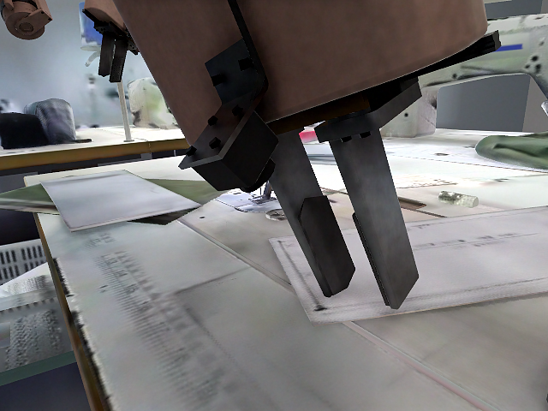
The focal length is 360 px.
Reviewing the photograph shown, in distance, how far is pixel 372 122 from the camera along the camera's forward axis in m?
0.12

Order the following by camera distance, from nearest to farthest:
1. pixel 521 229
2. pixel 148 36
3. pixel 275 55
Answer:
pixel 275 55 → pixel 148 36 → pixel 521 229

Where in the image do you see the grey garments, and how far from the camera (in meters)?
(63, 127), 1.157 meters

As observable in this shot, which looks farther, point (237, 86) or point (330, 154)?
point (330, 154)

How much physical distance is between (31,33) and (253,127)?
83.3 centimetres

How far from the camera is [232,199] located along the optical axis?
1.305ft

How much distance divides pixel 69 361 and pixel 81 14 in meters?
1.03

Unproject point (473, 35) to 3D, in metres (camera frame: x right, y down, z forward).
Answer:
(0.055, -0.047, 0.099)

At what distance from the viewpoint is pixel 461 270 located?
21.6 cm

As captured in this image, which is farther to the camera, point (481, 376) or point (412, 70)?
point (481, 376)

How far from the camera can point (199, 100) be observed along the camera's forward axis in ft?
0.53

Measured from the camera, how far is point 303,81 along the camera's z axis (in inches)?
4.77

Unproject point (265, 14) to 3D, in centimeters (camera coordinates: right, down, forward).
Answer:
(-0.3, -6.2, 11.7)

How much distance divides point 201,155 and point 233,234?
17.9 centimetres

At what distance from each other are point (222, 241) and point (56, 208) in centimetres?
22.3

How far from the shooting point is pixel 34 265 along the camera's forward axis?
916mm

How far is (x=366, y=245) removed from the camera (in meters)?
0.16

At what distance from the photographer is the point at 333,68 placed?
0.11 meters
